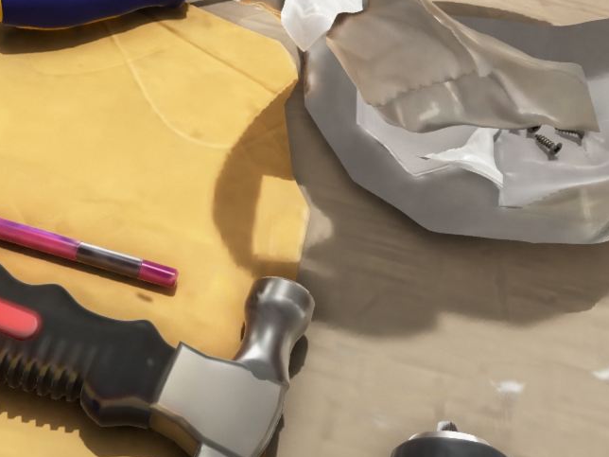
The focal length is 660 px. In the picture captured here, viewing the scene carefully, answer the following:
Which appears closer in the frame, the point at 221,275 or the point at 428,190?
the point at 221,275

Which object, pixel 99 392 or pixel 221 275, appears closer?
pixel 99 392

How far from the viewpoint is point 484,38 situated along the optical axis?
0.767 ft

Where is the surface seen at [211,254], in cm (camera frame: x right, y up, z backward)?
(-3.8, -1.1, -26.3)

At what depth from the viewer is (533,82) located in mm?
253

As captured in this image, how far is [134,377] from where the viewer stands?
0.204 m

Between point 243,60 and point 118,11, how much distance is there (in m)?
0.068

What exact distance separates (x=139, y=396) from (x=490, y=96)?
0.565ft

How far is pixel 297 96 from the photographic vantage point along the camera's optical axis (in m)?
0.332

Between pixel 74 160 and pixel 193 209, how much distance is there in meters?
0.057

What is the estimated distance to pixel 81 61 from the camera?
31.0 centimetres

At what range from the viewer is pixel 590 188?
0.299 m

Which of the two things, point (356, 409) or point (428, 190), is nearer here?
point (356, 409)

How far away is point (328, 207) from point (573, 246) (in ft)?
0.362

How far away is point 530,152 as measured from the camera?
1.124 feet

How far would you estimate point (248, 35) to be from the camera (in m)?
0.348

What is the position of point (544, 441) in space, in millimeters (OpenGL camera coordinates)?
(84, -76, -254)
